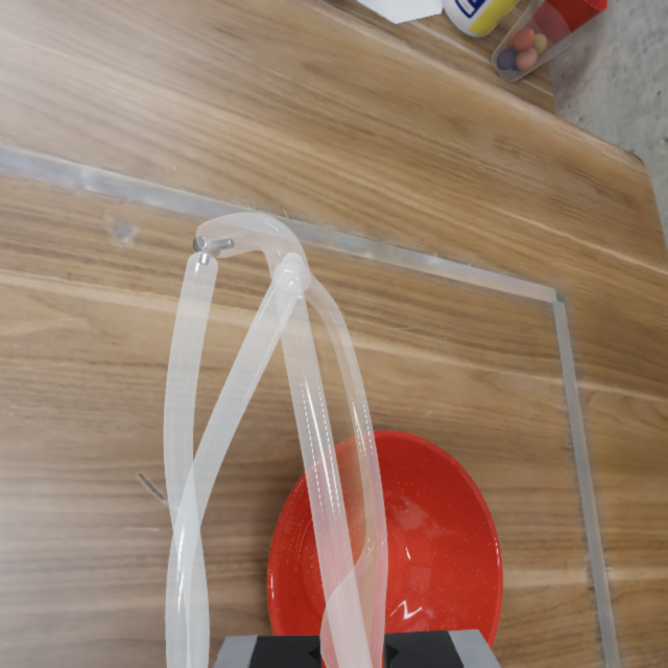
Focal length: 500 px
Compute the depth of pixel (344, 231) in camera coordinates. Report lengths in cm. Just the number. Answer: 42.2
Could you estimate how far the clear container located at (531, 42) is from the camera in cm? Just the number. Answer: 76.9
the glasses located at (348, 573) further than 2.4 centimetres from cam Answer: Yes
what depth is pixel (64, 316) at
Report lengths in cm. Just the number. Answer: 30.4
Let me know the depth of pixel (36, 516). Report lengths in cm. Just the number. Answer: 27.0
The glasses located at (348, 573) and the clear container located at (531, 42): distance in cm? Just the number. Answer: 90.7
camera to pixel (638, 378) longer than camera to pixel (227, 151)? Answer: Yes
